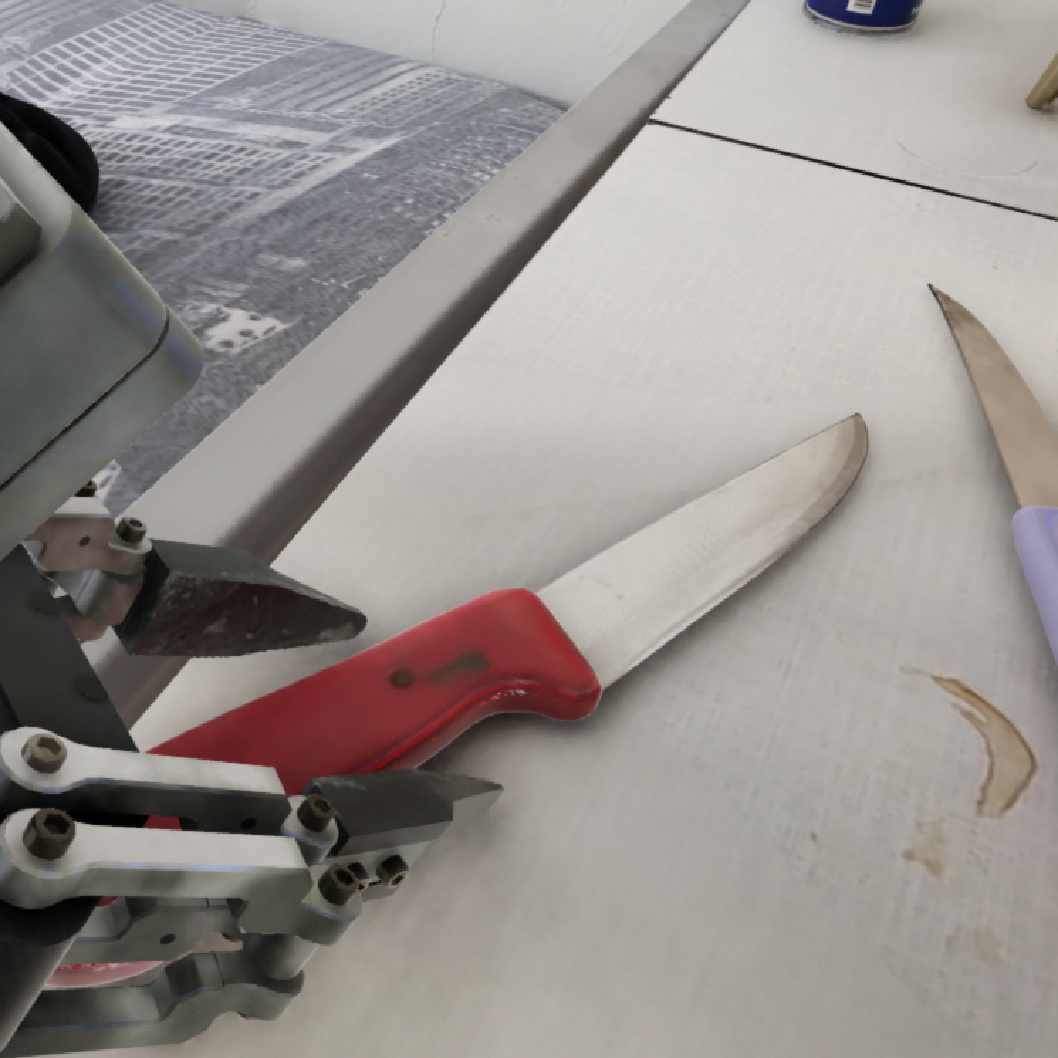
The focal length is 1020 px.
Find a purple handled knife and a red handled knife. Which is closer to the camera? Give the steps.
Purple handled knife: pixel (1050, 519), depth ~ 26.4 cm
Red handled knife: pixel (513, 661), depth ~ 22.7 cm
Depths: 22.7 < 26.4
Answer: red handled knife
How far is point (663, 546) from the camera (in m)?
0.265
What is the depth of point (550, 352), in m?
0.331
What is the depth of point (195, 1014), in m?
0.142
